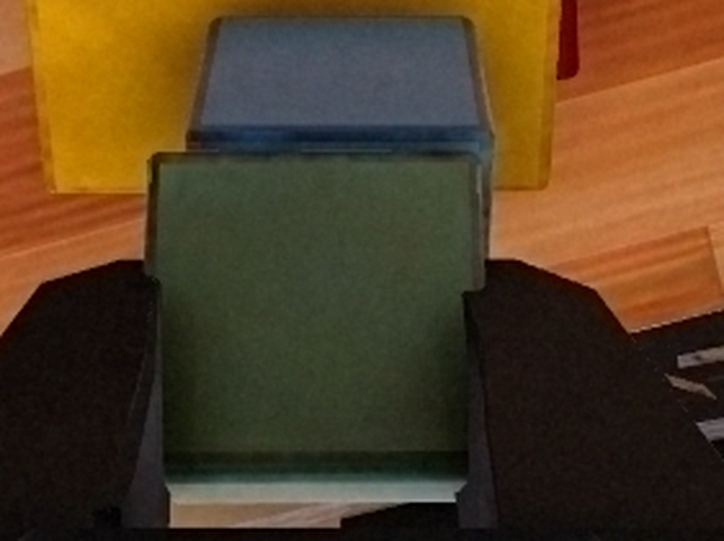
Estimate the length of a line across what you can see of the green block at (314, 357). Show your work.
Real size ≈ 3.1 cm
Opposite edges: (313, 152), (316, 501)
Apparent size = sqrt((316 - 313)^2 + (501 - 152)^2) = 349 px
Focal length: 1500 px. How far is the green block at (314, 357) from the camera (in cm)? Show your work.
Distance from the camera = focal length * real size / apparent size = 1500 * 3.1 / 349 = 13.3 cm
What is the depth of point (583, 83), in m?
0.238
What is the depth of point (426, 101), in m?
0.149
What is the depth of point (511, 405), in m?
0.113
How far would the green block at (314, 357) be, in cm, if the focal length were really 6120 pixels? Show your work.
Distance from the camera = focal length * real size / apparent size = 6120 * 3.1 / 349 = 54.4 cm
